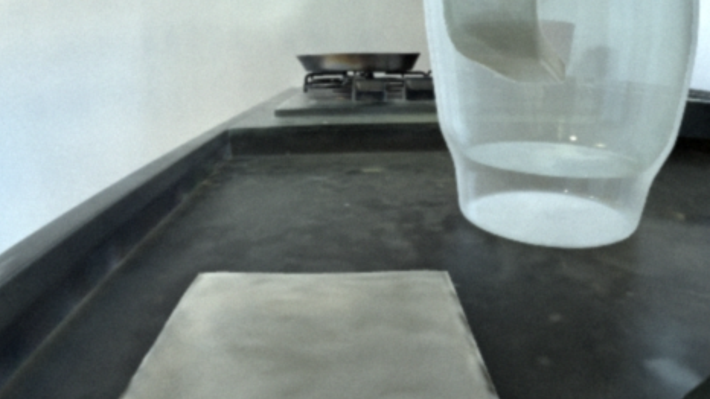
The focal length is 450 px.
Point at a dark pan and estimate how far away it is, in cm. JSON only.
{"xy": [322, 60], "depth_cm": 62.1}
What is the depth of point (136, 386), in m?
0.08
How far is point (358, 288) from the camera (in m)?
0.12
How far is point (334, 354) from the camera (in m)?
0.09
